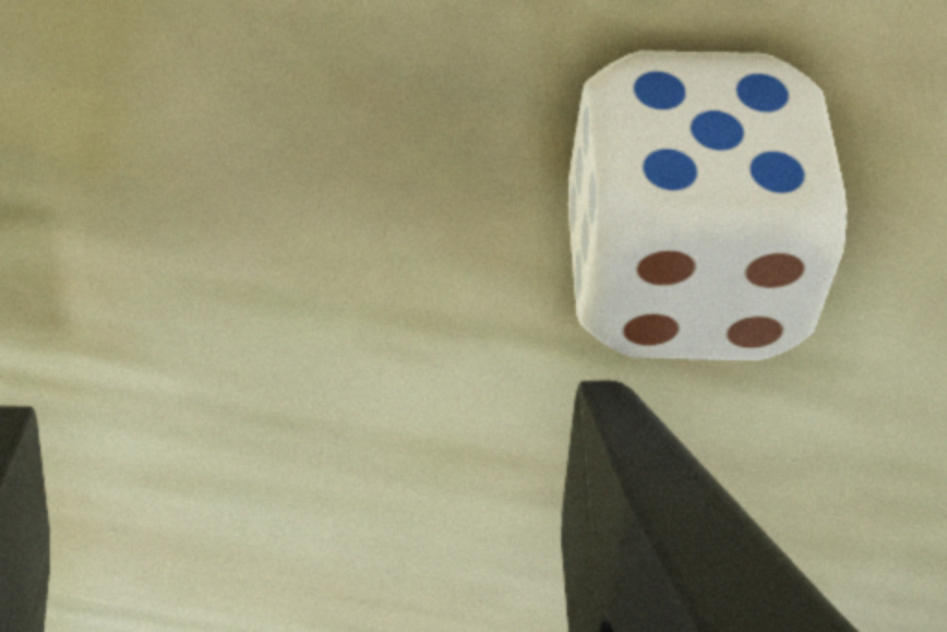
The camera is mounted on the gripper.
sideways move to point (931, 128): Right 0.04 m.
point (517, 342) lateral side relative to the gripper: Right.
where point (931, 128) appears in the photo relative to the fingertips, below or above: Above.
